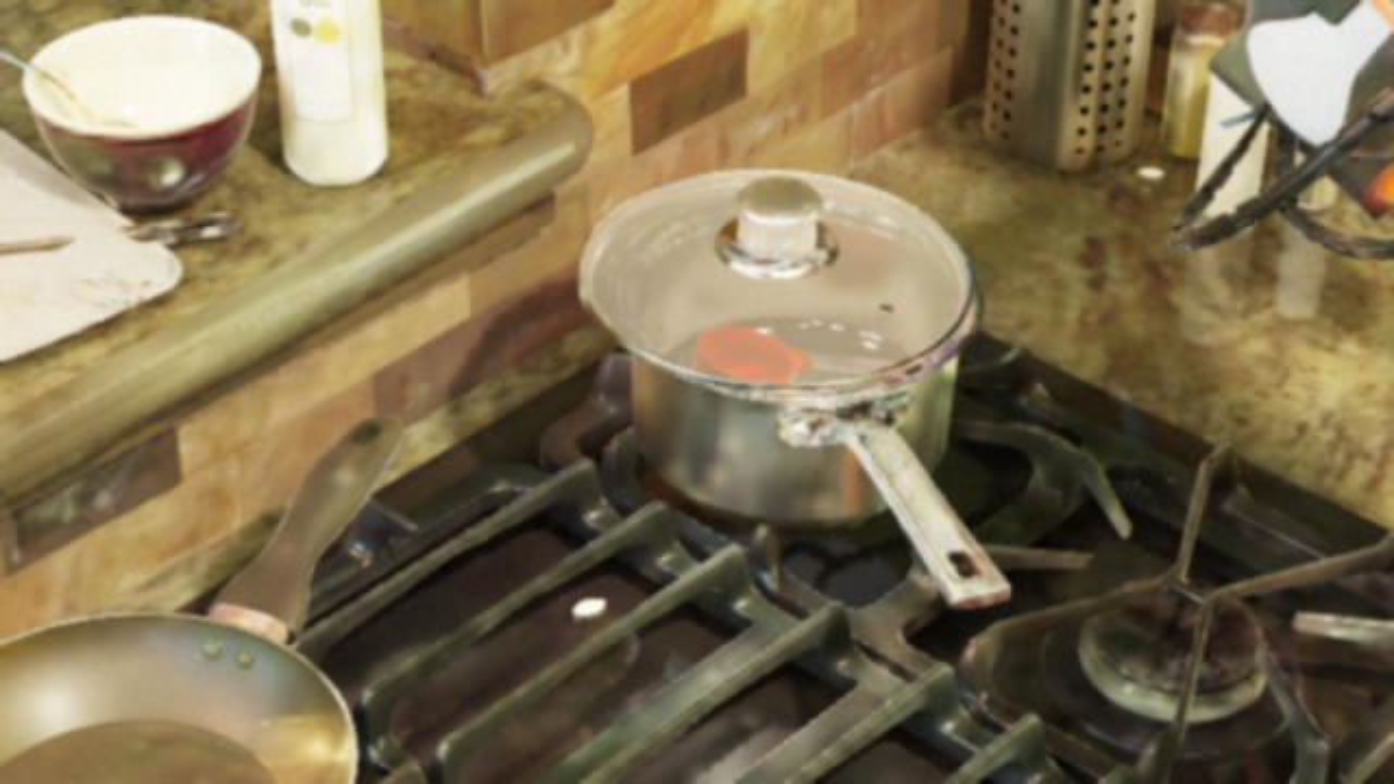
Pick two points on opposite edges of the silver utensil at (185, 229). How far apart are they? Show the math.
Actual size ≈ 5.5 cm
Opposite edges: (128, 237), (241, 223)
Size in pixels = √((241 - 128)² + (237 - 223)²) = 114 px
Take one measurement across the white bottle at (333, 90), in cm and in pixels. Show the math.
Actual size ≈ 5.1 cm
Opposite edges: (279, 94), (382, 87)
Size in pixels = √((382 - 279)² + (94 - 87)²) = 103 px
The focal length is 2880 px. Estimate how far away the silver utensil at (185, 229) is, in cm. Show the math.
Distance from the camera = focal length · actual size / size in pixels = 2880 · 5.5 / 114 = 138.9 cm
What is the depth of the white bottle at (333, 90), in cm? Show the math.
Distance from the camera = focal length · actual size / size in pixels = 2880 · 5.1 / 103 = 142.6 cm
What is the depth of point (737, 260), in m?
1.376
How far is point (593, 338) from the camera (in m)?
1.643
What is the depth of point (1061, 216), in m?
1.758
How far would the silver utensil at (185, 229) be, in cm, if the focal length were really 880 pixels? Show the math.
Distance from the camera = focal length · actual size / size in pixels = 880 · 5.5 / 114 = 42.5 cm
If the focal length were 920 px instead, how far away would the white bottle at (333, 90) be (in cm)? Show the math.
Distance from the camera = focal length · actual size / size in pixels = 920 · 5.1 / 103 = 45.6 cm
